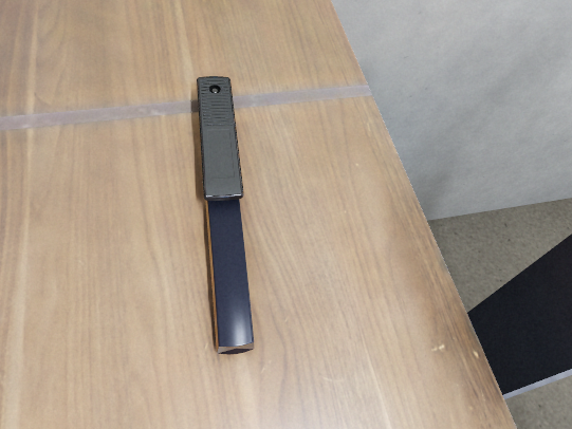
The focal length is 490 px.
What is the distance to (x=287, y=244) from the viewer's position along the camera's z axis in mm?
479

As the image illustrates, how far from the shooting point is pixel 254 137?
54.0cm

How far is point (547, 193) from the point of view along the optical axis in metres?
1.608

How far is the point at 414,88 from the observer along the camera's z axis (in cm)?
97.0

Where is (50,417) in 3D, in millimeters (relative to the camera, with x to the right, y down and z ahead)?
(-179, 154, 380)

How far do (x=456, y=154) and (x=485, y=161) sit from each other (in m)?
0.125

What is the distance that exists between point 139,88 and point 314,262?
287 millimetres

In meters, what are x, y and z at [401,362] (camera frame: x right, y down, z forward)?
(0.102, 0.131, 0.435)

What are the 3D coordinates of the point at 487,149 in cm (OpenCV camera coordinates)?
(53.0, -17.1, 125.7)

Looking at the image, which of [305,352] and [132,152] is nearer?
[305,352]

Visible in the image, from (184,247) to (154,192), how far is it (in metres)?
0.069

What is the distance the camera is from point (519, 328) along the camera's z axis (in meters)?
0.737

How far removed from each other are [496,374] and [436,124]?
552 mm

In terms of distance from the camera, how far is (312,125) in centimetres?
56.1

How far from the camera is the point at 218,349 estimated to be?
40.9 centimetres

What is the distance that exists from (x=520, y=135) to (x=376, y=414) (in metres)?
1.048

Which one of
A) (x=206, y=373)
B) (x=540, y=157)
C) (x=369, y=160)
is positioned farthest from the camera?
(x=540, y=157)

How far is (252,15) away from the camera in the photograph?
2.117 feet

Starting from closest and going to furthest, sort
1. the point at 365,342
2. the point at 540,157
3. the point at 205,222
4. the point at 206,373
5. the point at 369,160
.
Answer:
the point at 206,373, the point at 365,342, the point at 205,222, the point at 369,160, the point at 540,157

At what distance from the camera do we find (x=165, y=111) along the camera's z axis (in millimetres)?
543

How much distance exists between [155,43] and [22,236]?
0.284 m

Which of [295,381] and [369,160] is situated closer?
[295,381]

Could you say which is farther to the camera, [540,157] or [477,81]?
[540,157]
